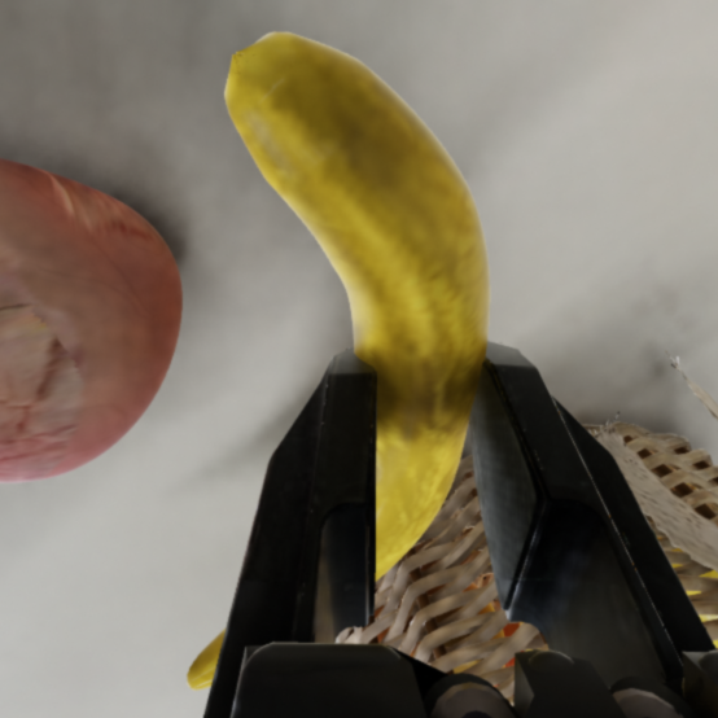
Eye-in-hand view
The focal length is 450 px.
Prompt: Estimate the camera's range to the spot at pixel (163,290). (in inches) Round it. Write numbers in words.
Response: four inches

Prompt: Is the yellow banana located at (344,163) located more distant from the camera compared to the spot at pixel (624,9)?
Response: nope

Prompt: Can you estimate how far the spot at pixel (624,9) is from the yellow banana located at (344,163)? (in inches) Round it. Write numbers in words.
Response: five inches

